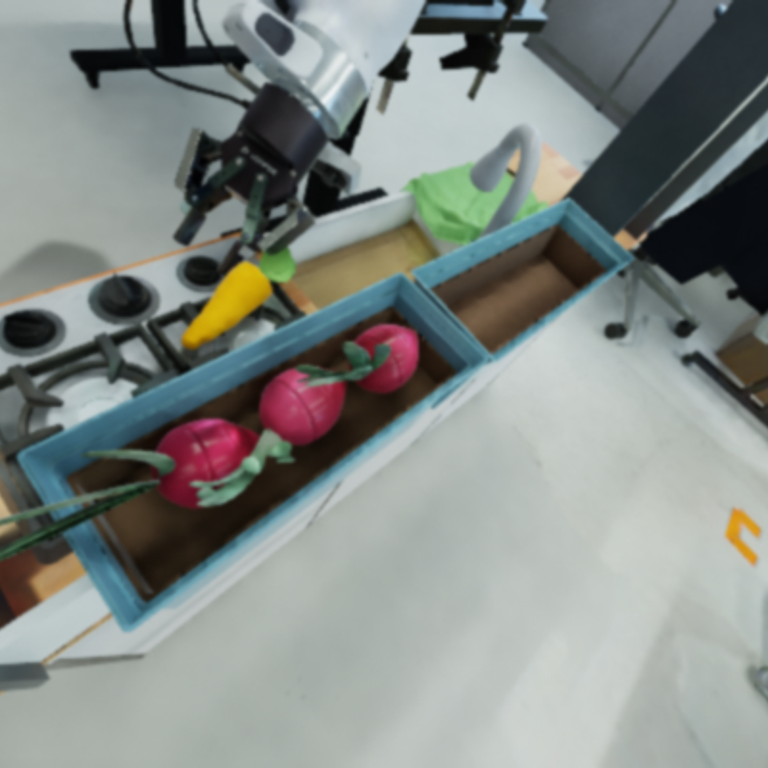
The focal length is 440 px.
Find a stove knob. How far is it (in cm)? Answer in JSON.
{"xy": [137, 294], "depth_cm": 41.2}
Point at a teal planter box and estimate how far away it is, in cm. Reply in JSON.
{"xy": [538, 283], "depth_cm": 49.5}
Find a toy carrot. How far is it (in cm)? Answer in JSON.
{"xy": [235, 306], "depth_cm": 40.3}
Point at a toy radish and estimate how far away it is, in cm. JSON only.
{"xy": [219, 454], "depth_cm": 23.1}
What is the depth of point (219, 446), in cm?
23.3
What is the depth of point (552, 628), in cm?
100.4
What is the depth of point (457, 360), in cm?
33.4
